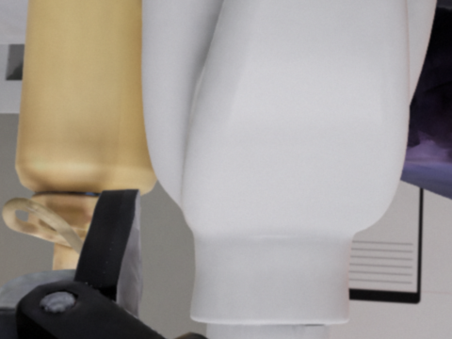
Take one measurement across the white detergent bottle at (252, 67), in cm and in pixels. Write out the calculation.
Actual size ≈ 9.5 cm
Opposite edges: (141, 67), (421, 67)
Apparent size = 421 - 141 = 280 px
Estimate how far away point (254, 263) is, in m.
0.28
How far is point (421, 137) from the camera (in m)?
0.40
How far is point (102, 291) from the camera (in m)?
0.12
